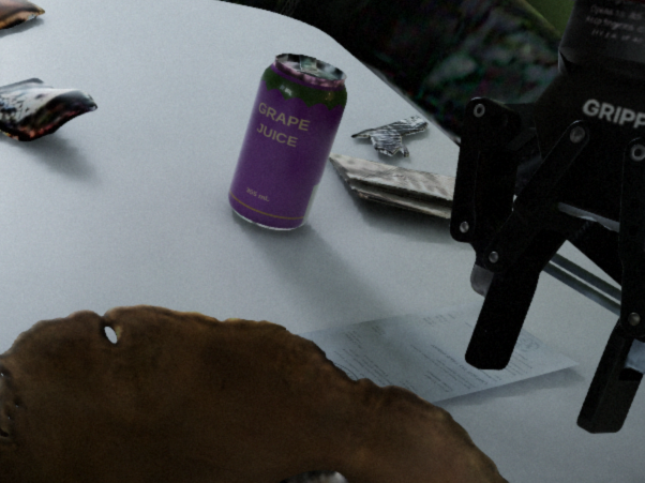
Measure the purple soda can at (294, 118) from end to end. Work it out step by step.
Real span ≈ 13.1 cm
Opposite edges: (261, 227), (313, 57)
Span in pixels = √((313 − 261)² + (227 − 57)²) = 178 px
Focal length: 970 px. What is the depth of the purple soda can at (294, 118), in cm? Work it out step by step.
Distance from the camera = focal length × real span ÷ span in pixels = 970 × 13.1 ÷ 178 = 71.4 cm
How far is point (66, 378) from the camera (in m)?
0.429
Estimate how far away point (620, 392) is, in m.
0.347
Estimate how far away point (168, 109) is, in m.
0.924
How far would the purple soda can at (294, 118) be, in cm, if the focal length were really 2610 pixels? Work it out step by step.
Distance from the camera = focal length × real span ÷ span in pixels = 2610 × 13.1 ÷ 178 = 192.1 cm
